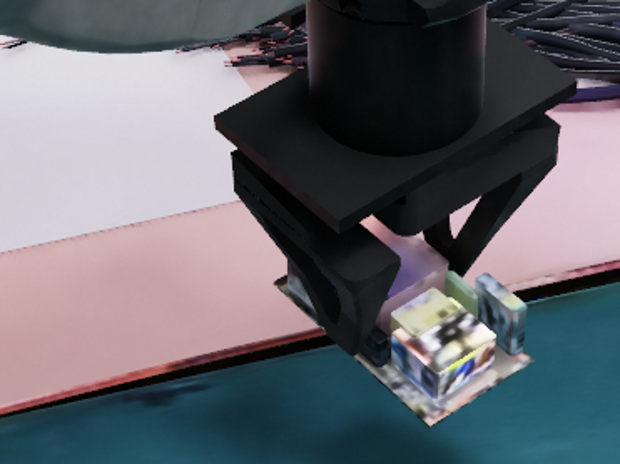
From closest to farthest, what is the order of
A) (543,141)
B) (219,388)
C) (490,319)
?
1. (543,141)
2. (490,319)
3. (219,388)

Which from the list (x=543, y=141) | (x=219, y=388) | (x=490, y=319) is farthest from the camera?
(x=219, y=388)

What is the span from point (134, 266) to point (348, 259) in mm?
273

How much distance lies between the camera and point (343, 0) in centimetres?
60.6

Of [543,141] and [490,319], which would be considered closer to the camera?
[543,141]

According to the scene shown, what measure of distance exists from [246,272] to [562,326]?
0.469ft

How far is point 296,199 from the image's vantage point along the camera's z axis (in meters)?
0.665

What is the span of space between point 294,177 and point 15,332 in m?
0.268

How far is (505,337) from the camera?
72.1 centimetres

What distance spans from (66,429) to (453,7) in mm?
300

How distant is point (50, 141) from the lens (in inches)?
39.64

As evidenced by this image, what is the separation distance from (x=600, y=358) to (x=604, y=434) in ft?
0.173

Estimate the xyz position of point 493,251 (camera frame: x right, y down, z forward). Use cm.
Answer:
(8.3, 0.9, 91.2)

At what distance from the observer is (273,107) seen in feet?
2.179

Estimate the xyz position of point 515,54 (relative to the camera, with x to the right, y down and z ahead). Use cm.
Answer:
(6.9, -6.0, 67.9)

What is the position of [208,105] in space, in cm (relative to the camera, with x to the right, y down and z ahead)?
(-5.2, -6.4, 103.1)

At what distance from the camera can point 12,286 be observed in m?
0.901

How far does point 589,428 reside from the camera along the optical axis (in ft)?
2.663

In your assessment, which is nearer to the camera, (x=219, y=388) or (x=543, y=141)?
(x=543, y=141)

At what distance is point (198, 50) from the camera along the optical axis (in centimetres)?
108.3

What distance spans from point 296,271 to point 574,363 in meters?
0.186

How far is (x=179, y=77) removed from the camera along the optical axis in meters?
1.058
